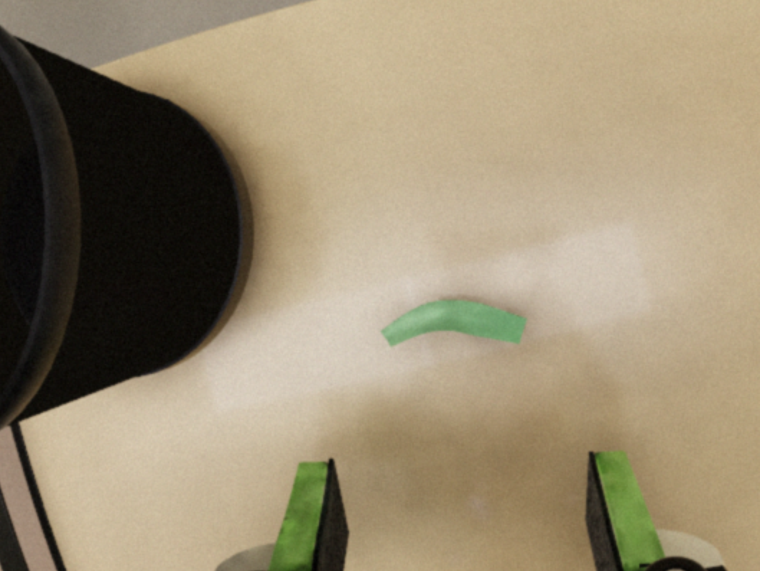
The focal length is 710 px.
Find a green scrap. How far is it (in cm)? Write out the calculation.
Location: (436, 320)
Endpoints: (392, 323), (527, 320)
Size in the image = √((527 − 392)² + (323 − 320)²) = 135 px
Physical size ≈ 3.5 cm
Depth = focal length × physical size ÷ size in the image = 710 × 3.5 ÷ 135 = 18.4 cm
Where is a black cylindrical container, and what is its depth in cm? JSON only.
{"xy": [19, 232], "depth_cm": 18.0}
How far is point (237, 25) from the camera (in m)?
0.19
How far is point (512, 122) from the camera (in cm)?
18.6
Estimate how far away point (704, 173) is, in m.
0.18
